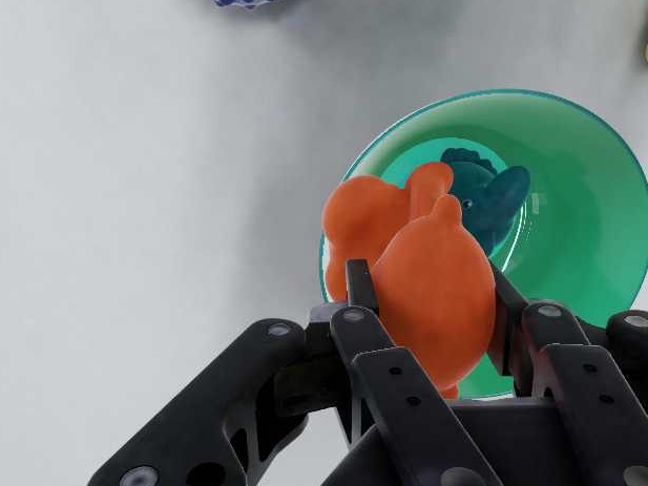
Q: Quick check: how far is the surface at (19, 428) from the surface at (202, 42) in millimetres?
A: 302 mm
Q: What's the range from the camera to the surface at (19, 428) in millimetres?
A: 360 mm
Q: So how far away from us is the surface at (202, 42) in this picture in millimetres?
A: 271 mm
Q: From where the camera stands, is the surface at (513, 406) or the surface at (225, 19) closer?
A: the surface at (513, 406)
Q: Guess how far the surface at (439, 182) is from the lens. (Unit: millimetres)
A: 186 mm
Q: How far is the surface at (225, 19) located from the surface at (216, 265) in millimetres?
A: 144 mm
